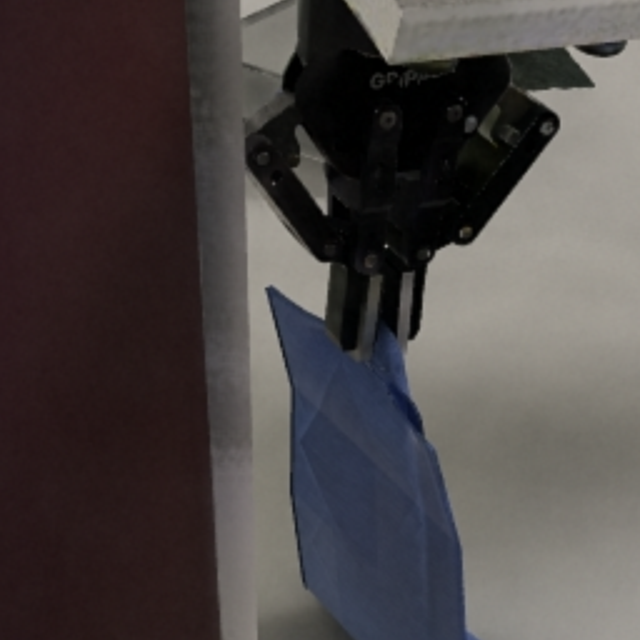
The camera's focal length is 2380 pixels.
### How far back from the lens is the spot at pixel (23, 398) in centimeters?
40

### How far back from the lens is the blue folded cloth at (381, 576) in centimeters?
93

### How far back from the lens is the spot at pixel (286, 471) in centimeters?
111

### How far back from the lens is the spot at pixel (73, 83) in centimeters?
39

